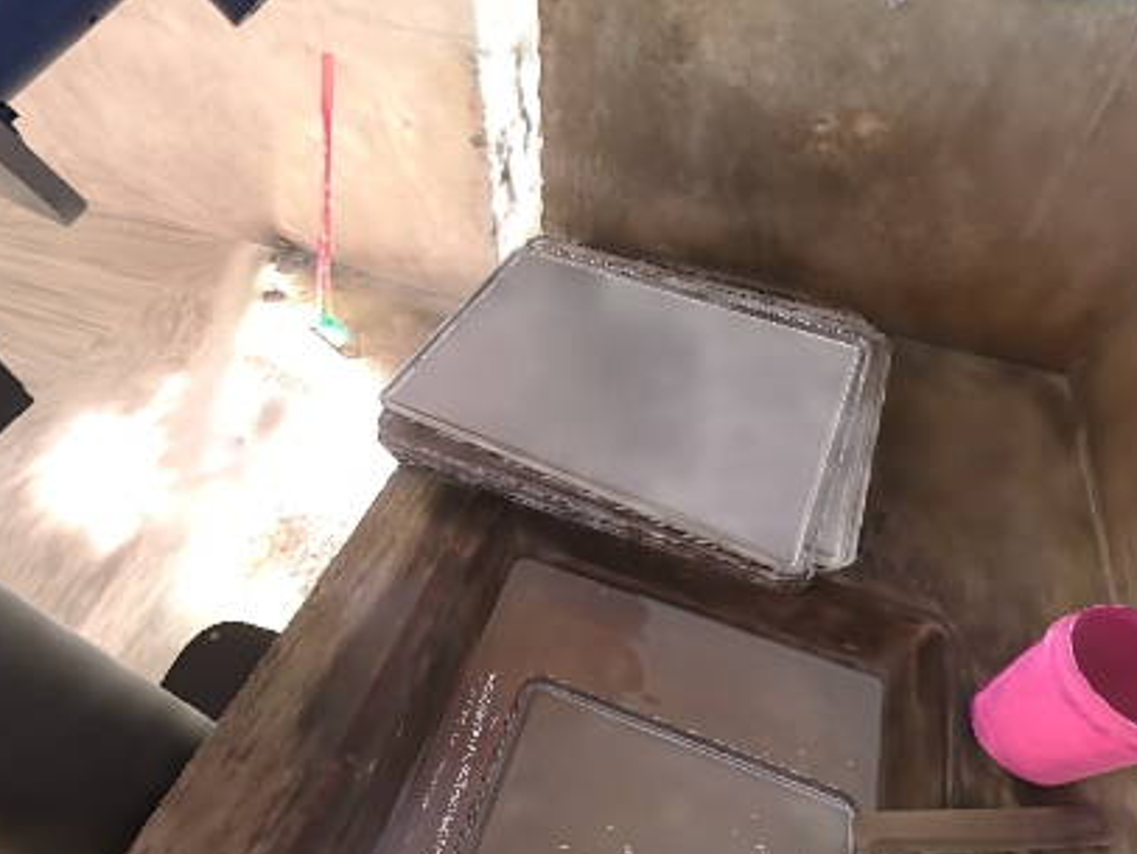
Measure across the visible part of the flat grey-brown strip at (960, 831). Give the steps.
Real size ~ 18.4 cm
Edge pixels: (851, 836), (1103, 826)
Apparent size = sqrt((1103 - 851)**2 + (836 - 826)**2) = 252 px
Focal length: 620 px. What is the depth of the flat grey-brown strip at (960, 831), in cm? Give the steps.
Distance = focal length * real size / apparent size = 620 * 18.4 / 252 = 45.3 cm
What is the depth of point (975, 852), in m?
0.446
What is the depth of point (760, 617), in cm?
65.1
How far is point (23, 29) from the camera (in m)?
0.317
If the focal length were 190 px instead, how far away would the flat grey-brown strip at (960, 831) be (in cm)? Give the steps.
Distance = focal length * real size / apparent size = 190 * 18.4 / 252 = 13.9 cm
